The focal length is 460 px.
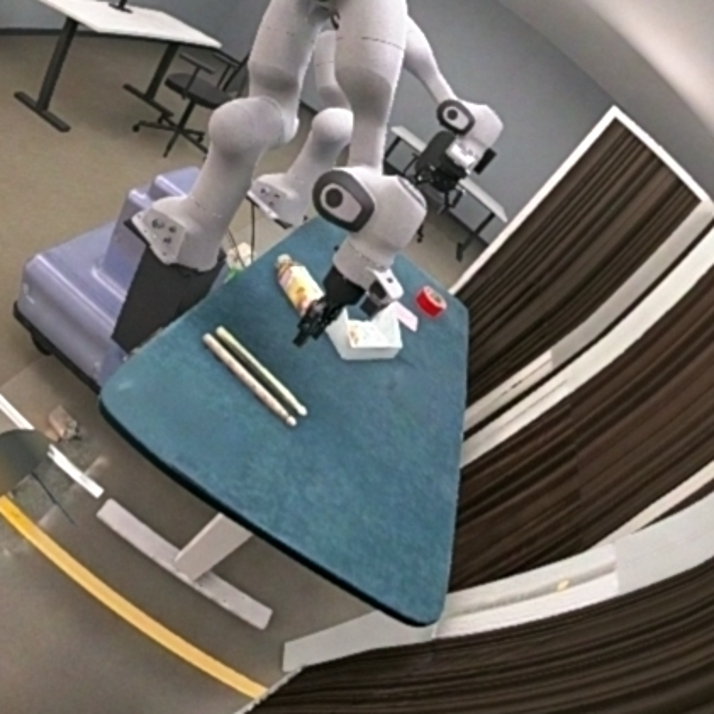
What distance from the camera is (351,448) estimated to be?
881 millimetres

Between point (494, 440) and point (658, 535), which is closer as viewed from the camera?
point (658, 535)

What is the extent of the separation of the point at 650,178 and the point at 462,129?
85.8cm

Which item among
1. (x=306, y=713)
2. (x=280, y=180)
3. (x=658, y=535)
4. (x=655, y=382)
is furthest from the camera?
(x=280, y=180)

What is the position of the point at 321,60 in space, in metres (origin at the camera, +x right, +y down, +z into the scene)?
(-0.087, -0.833, 1.095)

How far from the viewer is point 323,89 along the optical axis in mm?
1139

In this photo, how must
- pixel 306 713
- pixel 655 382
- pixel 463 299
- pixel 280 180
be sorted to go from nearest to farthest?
pixel 306 713, pixel 655 382, pixel 280 180, pixel 463 299

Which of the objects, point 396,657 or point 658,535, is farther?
point 396,657

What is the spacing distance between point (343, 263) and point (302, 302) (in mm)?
337

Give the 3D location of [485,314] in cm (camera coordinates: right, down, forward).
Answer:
(53.3, -17.2, 183.3)

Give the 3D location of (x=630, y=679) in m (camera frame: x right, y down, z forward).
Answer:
(0.294, 0.338, 0.339)

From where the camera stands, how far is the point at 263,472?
71.6 centimetres

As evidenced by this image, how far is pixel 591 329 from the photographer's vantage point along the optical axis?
1.62 meters

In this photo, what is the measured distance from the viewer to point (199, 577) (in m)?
1.17

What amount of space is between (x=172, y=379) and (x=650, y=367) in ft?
3.76

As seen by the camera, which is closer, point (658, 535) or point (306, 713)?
point (658, 535)

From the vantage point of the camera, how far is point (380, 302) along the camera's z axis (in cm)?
74.6

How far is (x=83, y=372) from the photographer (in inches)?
47.38

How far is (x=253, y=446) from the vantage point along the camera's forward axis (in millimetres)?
737

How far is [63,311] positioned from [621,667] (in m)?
1.43

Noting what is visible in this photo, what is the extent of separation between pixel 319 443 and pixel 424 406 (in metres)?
0.39

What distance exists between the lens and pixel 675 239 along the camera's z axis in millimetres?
1368

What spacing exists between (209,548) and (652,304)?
132.6cm
